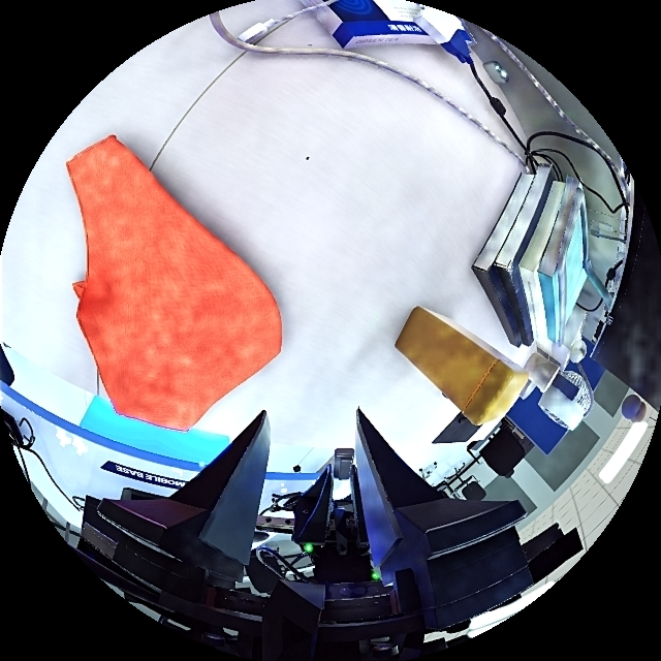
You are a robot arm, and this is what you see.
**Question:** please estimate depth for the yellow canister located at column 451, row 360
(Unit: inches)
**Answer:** 7.4in.

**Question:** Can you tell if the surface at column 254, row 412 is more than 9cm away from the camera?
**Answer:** Yes.

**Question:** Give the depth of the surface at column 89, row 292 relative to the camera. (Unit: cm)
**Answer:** 9.8cm.

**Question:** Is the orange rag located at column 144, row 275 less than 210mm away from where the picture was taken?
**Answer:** Yes.

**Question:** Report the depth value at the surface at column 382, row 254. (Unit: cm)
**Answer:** 19.9cm.

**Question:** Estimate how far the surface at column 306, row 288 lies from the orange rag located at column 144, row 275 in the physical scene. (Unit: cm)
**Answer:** 12.4cm.

